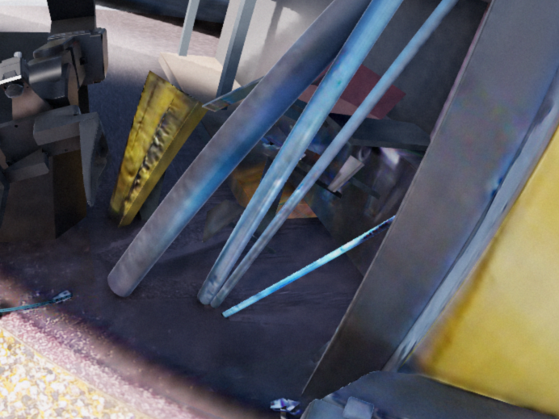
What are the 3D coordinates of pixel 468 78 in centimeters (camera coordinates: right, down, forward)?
(17.3, -12.2, 35.7)

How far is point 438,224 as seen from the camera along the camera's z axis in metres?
0.43

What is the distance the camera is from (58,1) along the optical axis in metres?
0.62

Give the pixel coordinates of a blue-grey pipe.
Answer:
(444,5)

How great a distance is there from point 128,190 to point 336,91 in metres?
0.52

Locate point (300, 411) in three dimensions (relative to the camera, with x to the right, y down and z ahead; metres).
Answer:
(0.030, 0.308, 0.601)

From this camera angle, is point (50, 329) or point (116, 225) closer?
point (50, 329)

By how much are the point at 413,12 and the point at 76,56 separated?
68.7cm

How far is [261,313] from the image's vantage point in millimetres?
752

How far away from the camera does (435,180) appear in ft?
1.35

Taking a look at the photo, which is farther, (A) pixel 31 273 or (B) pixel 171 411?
(A) pixel 31 273

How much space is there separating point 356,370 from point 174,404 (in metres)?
0.27

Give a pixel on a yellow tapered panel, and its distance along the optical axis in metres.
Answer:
(145, 168), 0.798 metres

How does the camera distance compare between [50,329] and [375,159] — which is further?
[375,159]

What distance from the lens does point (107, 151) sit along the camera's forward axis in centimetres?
42.4

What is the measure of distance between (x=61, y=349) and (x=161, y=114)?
0.45 m

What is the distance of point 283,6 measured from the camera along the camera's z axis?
1320mm

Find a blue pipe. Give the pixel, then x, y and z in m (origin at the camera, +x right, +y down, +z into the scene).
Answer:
(367,28), at (0.092, -0.194, 0.423)

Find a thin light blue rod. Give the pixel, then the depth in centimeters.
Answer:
[301, 271], 65.8 centimeters

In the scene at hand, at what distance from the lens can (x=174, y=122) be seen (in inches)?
30.76

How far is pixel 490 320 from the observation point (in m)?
0.41

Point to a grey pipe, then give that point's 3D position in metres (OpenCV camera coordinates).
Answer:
(291,69), at (0.012, -0.163, 0.477)
